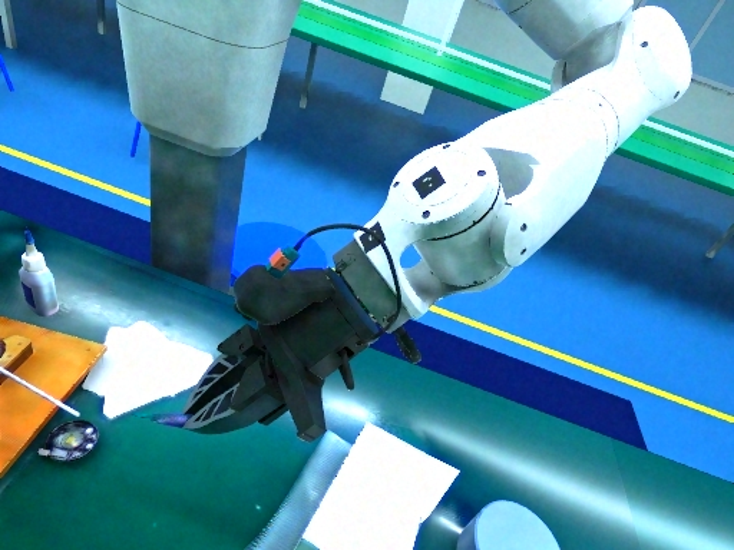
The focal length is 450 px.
Compute the depth of the white cloth at x=122, y=370 in camera coordinates.

I'd say 501 mm.

Estimate depth: the white glue bottle at x=43, y=290.

505 mm or so.

What's the camera's distance to the white box at x=373, y=512?

I'd estimate 391 mm.

What's the z-distance of the spot at x=731, y=503 from the camera?

Approximately 606 mm.

Which is farther from the spot the photo was taken from, the spot at x=132, y=32 or the spot at x=668, y=484?

The spot at x=668, y=484 is deeper.

Out of the spot at x=396, y=354 and the spot at x=568, y=166, which one is the farther away?

The spot at x=396, y=354 is more distant.

As seen in the photo, which lies farther from the camera: the spot at x=274, y=337 or the spot at x=171, y=232?

The spot at x=171, y=232 is more distant.

